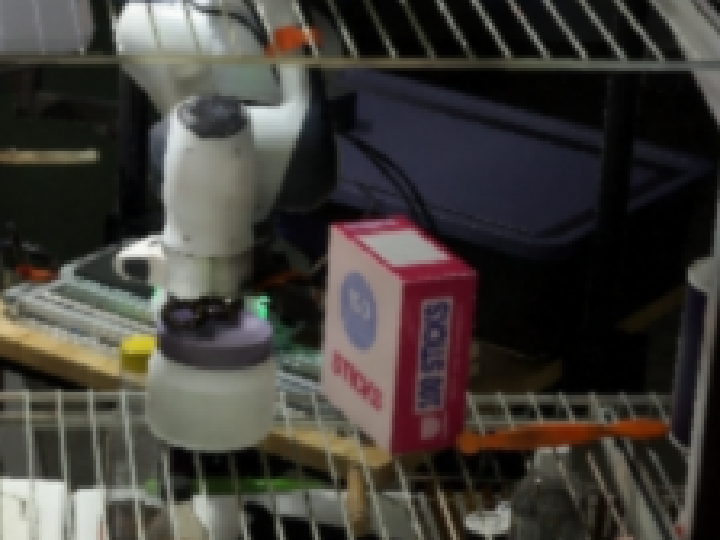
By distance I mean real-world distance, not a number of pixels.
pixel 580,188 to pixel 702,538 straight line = 5 ft
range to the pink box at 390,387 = 7 ft
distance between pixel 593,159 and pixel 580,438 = 5 ft
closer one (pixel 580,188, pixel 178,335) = pixel 178,335
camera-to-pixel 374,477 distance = 10 ft
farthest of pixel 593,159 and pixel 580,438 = pixel 593,159
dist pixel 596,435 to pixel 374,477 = 3 ft
